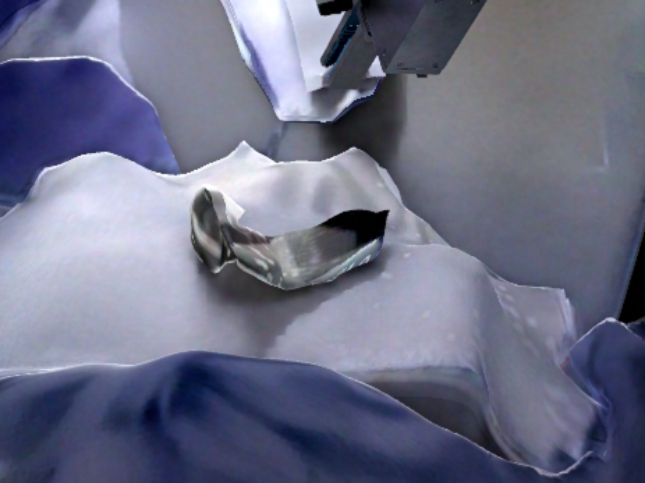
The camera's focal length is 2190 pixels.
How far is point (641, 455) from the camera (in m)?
1.48
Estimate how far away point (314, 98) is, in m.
1.60
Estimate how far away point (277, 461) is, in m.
1.32
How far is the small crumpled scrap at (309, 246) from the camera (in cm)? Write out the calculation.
Real size ≈ 12.7 cm
Edge pixels: (191, 229), (376, 256)
Size in the image = √((376 − 191)² + (256 − 229)²) = 187 px
Depth = focal length × real size / size in the image = 2190 × 12.7 / 187 = 148.7 cm
